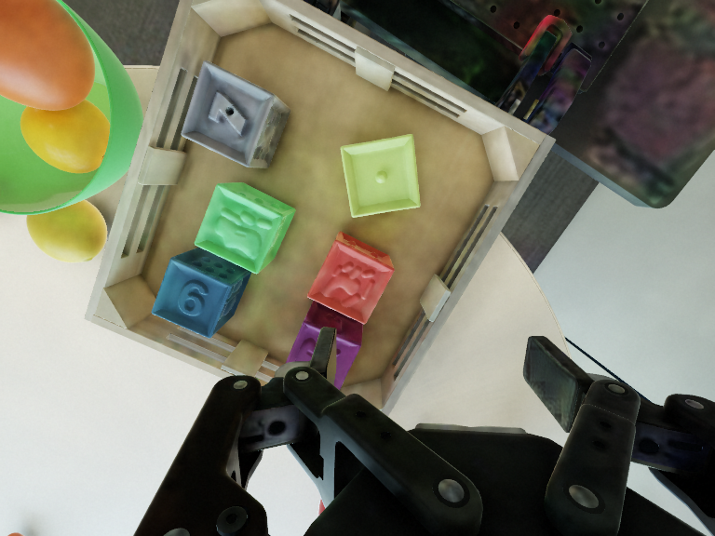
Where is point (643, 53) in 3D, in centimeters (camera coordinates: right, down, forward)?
(27.0, -20.3, 31.7)

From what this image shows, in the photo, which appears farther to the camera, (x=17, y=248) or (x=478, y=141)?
(x=17, y=248)

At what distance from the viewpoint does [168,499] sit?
0.066 meters

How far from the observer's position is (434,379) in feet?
1.180

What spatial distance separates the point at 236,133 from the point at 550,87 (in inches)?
10.32

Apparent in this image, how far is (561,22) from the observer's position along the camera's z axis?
29.1 centimetres

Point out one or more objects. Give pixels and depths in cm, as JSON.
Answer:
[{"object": "gray block", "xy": [233, 103], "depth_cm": 24.3}, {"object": "light green block", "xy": [378, 189], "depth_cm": 25.9}, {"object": "red block", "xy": [350, 277], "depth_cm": 27.2}, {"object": "blue block", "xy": [189, 294], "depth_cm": 28.1}]

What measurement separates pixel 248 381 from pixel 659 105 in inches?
17.44

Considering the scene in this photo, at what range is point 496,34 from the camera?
0.307 metres

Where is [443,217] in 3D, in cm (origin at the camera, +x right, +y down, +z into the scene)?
(8.0, -4.7, 31.2)

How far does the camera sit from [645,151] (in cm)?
33.9

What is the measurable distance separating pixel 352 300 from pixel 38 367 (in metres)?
0.363

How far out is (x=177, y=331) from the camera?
319mm

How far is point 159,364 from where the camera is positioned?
0.362m

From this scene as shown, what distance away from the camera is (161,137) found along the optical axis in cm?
27.1

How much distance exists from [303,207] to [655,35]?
366mm

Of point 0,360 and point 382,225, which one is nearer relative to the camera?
point 382,225

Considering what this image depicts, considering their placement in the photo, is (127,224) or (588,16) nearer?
(127,224)
